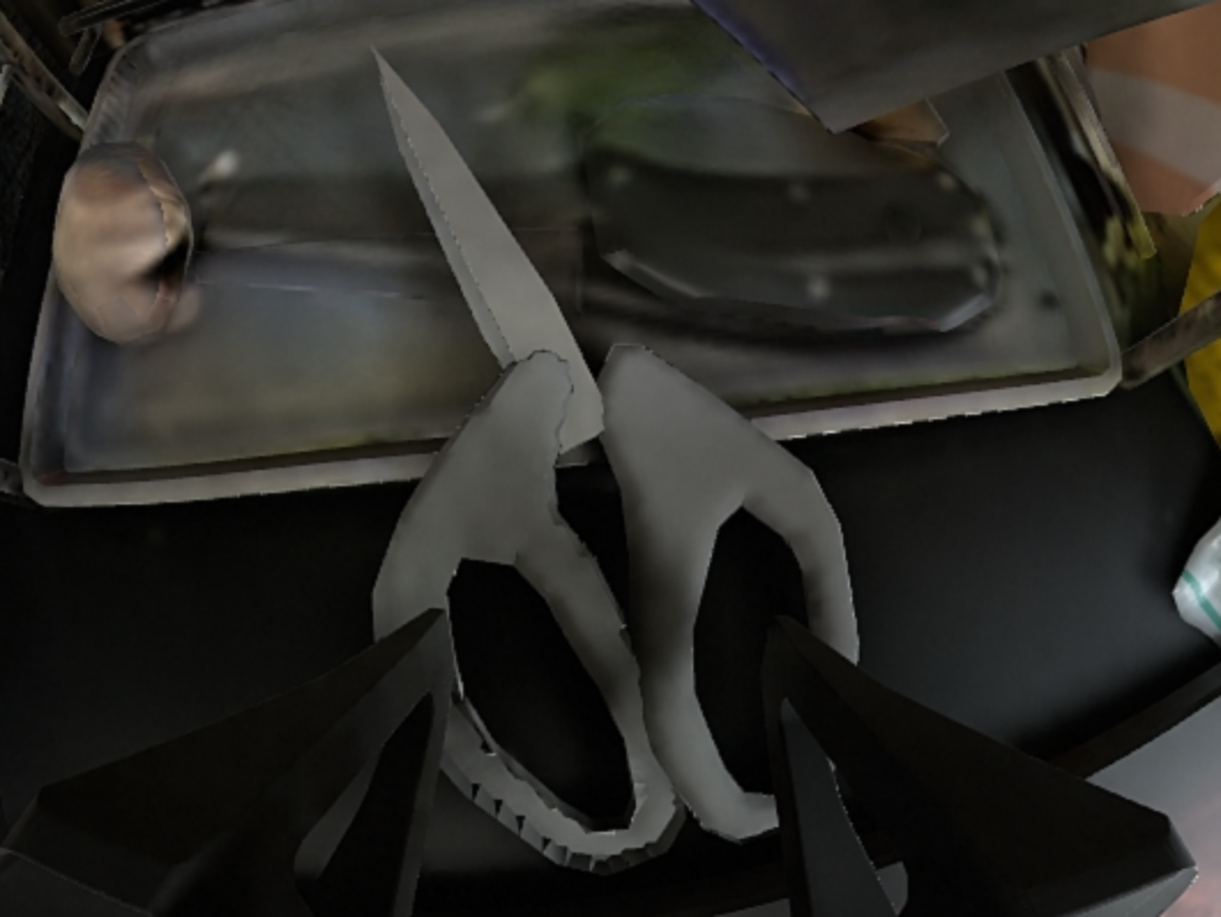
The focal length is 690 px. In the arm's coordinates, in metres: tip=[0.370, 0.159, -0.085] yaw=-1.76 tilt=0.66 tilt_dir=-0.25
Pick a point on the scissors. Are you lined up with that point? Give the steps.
Scissors: at (694, 461)
Spot straight below the gripper: (605, 640)
Offset right in the image ≈ 0.016 m
Offset up in the image ≈ 0.035 m
Image right, in the arm's axes = (cos(yaw), sin(yaw)) = (cos(-1.76), sin(-1.76)) = (-0.188, -0.982)
Image up, in the arm's axes = (-sin(yaw), cos(yaw)) = (0.982, -0.188)
Move = offset right · image right + offset up · image up = 0.016 · (-0.188, -0.982) + 0.035 · (0.982, -0.188) = (0.031, -0.022) m
Goal = tip + move = (0.370, 0.159) + (0.031, -0.022) = (0.401, 0.137) m
Length of the move = √(0.031² + (-0.022)²) = 0.038 m
Lined up (within 0.02 m)? 0.038 ≥ 0.02, so no
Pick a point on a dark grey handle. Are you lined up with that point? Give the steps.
Dark grey handle: at (816, 245)
Spot straight below the gripper: (605, 640)
Offset right in the image ≈ 0.050 m
Offset up in the image ≈ 0.090 m
Image right, in the arm's axes = (cos(yaw), sin(yaw)) = (cos(-1.76), sin(-1.76)) = (-0.188, -0.982)
Image up, in the arm's axes = (-sin(yaw), cos(yaw)) = (0.982, -0.188)
Move = offset right · image right + offset up · image up = 0.050 · (-0.188, -0.982) + 0.090 · (0.982, -0.188) = (0.079, -0.066) m
Goal = tip + move = (0.370, 0.159) + (0.079, -0.066) = (0.449, 0.093) m
Length of the move = √(0.079² + (-0.066)²) = 0.103 m
Lined up (within 0.02 m)? 0.103 ≥ 0.02, so no
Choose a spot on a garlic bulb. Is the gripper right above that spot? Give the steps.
Garlic bulb: at (109, 217)
Spot straight below the gripper: (605, 640)
Offset right in the image ≈ -0.125 m
Offset up in the image ≈ 0.086 m
Image right, in the arm's axes = (cos(yaw), sin(yaw)) = (cos(-1.76), sin(-1.76)) = (-0.188, -0.982)
Image up, in the arm's axes = (-sin(yaw), cos(yaw)) = (0.982, -0.188)
Move = offset right · image right + offset up · image up = -0.125 · (-0.188, -0.982) + 0.086 · (0.982, -0.188) = (0.108, 0.107) m
Goal = tip + move = (0.370, 0.159) + (0.108, 0.107) = (0.478, 0.266) m
Length of the move = √(0.108² + 0.107²) = 0.152 m
Lined up (within 0.02 m)? 0.152 ≥ 0.02, so no
